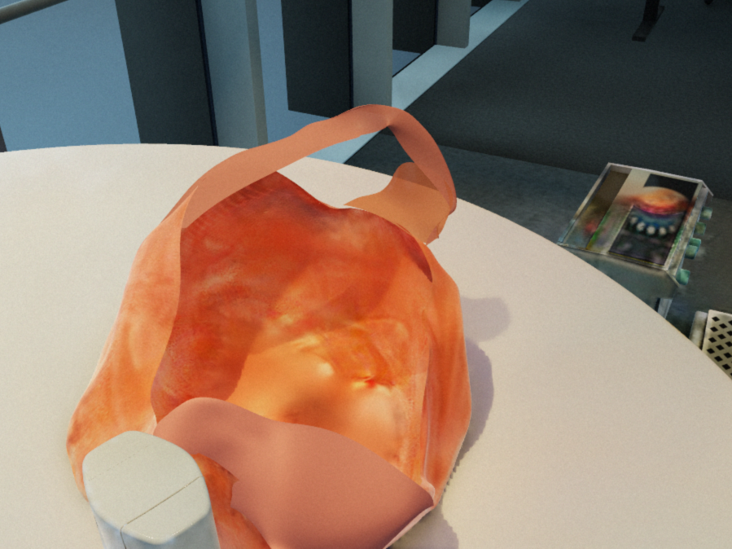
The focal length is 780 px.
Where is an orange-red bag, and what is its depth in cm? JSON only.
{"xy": [279, 357], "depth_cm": 45.3}
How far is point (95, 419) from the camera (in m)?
0.38
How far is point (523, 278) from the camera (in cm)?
51.1
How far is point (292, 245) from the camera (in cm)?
48.5
